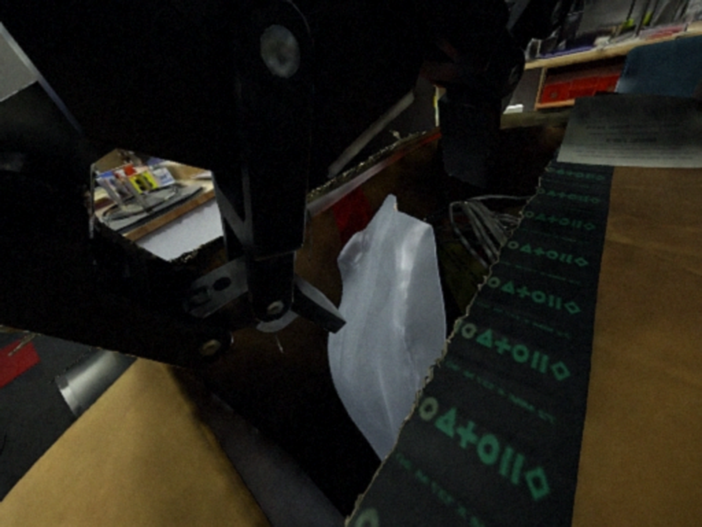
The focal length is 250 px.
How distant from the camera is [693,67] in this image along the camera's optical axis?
1.065 m

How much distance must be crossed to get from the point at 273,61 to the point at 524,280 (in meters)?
0.117

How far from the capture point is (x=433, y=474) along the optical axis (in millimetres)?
61

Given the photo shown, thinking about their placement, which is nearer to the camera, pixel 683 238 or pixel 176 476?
pixel 176 476

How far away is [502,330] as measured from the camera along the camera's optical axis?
0.090m

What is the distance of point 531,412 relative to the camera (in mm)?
69

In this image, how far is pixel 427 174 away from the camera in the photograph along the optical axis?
35.9cm

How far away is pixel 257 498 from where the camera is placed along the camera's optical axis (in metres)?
0.077

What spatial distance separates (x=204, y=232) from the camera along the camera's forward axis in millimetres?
1361

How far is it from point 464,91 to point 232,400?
246mm

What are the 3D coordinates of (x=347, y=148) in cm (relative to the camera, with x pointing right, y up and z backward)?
(-0.1, 2.7, -6.0)

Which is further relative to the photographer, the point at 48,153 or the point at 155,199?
the point at 155,199

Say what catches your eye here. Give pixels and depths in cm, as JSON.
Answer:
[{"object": "grey coil", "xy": [491, 221], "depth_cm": 20.5}]

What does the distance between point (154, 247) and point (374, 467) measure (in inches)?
53.52

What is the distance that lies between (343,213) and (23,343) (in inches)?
8.67

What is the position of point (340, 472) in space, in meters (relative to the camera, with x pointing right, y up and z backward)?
(-0.010, -0.211, -0.253)

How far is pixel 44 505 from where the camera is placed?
97 mm

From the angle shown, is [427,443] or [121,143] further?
[427,443]
